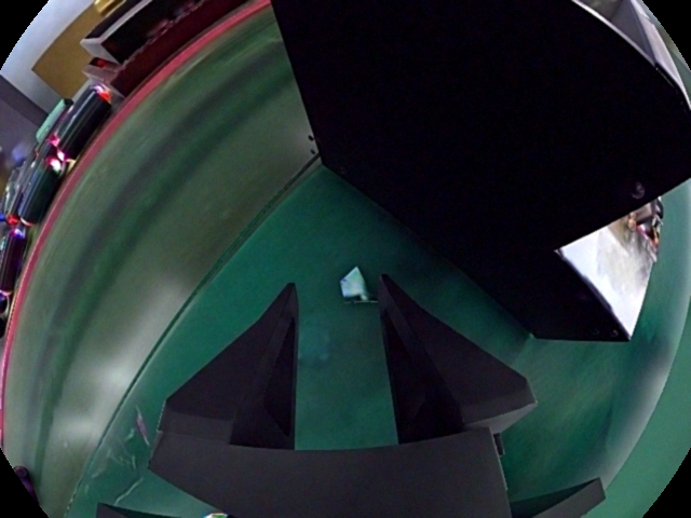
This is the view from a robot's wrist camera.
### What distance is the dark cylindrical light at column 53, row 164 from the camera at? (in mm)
216 mm

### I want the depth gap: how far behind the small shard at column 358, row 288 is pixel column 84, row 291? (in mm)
28 mm

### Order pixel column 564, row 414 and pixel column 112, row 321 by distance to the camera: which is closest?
pixel column 564, row 414

